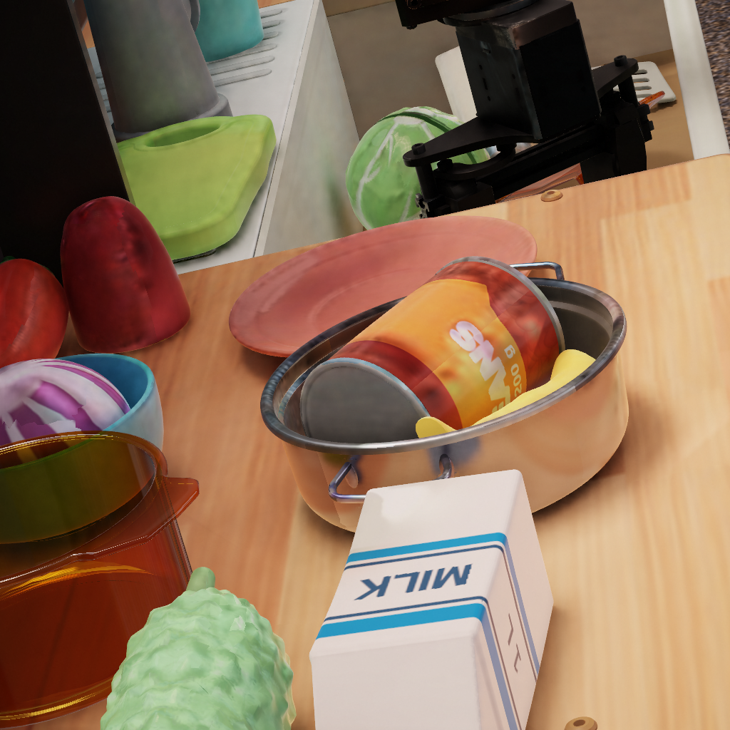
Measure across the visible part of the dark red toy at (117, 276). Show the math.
Physical span ≈ 5.0 cm
Edge pixels: (92, 199), (141, 348)
Apparent span = √((141 − 92)² + (348 − 199)²) = 157 px
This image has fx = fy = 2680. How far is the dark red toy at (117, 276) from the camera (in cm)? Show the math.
Distance = focal length × physical span ÷ apparent span = 2680 × 5.0 ÷ 157 = 85.4 cm
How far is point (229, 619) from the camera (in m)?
0.582
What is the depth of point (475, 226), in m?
0.846
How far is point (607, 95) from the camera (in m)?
1.010
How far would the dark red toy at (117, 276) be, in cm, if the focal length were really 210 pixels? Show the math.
Distance = focal length × physical span ÷ apparent span = 210 × 5.0 ÷ 157 = 6.7 cm
